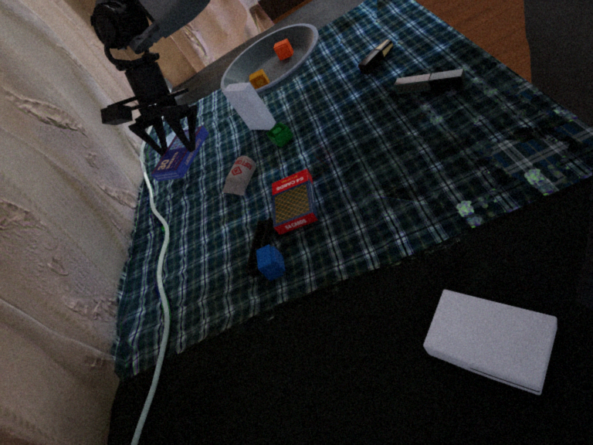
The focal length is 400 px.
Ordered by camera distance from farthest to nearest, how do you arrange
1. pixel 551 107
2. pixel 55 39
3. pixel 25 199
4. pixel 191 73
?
1. pixel 191 73
2. pixel 55 39
3. pixel 25 199
4. pixel 551 107

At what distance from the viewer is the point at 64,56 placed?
0.700 m

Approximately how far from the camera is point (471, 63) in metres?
0.579

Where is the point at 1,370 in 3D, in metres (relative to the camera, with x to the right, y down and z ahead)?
(-0.291, 0.146, 0.391)

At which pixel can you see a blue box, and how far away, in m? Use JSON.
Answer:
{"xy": [179, 165], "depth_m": 0.683}

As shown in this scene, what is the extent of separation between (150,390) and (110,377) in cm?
6.8

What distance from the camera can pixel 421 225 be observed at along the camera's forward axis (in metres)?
0.450

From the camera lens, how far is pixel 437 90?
57.9 cm

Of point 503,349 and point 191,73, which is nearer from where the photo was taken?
point 503,349

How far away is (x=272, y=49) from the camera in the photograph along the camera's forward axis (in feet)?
2.974

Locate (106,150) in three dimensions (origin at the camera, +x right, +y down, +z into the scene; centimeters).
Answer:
(-35.9, -13.7, 75.0)

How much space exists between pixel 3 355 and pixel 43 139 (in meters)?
0.379

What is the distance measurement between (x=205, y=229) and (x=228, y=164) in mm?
152

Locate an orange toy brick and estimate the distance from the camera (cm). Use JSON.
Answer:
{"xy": [282, 51], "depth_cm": 85.1}

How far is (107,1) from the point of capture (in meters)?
0.617

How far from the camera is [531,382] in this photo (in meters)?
0.296

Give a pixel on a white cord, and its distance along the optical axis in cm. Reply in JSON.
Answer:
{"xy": [166, 322], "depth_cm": 53.6}

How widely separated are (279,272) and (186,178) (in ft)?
1.190

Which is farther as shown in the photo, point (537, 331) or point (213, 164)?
point (213, 164)

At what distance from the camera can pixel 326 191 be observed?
1.821ft
